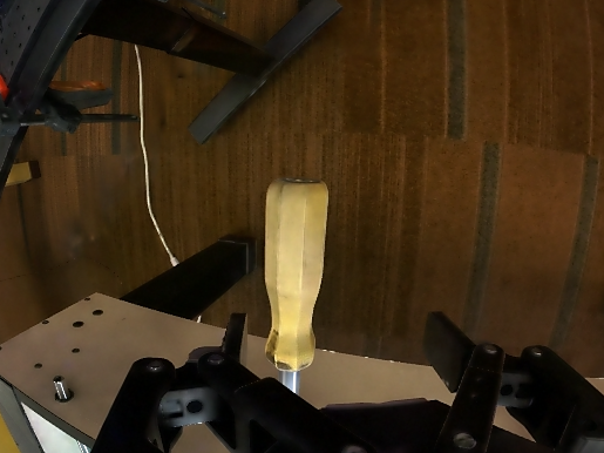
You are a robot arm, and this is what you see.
The alignment correction needed for point (25, 58) in the gripper's own frame is 12.8 inches to the left and 8.2 inches up.
Going by the hand-eye camera, the hand must shift toward point (48, 65) up.
Right now, the foosball stick near (287, 279) is 2.1 inches from the gripper tips.
